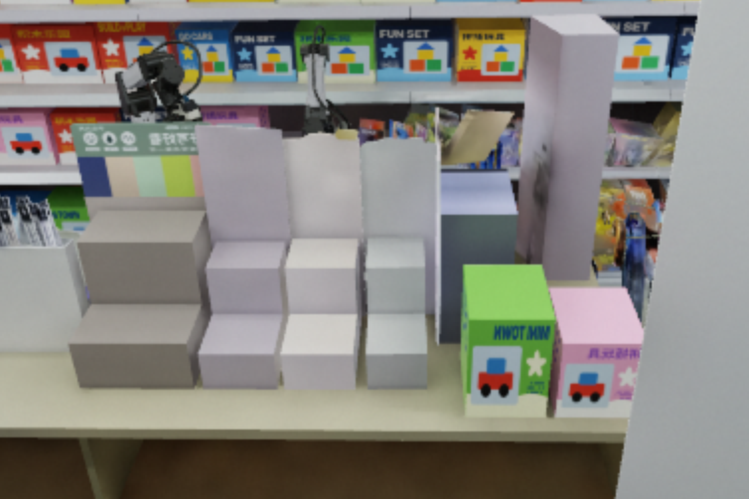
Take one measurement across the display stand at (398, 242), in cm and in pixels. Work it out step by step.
Actual size ~ 55.5 cm
Edges: (398, 139), (398, 389)
Size in pixels = 389 - 139 = 250 px
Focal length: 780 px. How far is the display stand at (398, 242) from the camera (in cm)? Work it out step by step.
Depth = focal length * actual size / size in pixels = 780 * 55.5 / 250 = 173.2 cm
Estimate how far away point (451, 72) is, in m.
3.152
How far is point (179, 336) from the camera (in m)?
1.710
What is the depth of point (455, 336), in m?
1.868
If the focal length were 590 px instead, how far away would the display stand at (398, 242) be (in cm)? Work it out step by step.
Depth = focal length * actual size / size in pixels = 590 * 55.5 / 250 = 131.0 cm
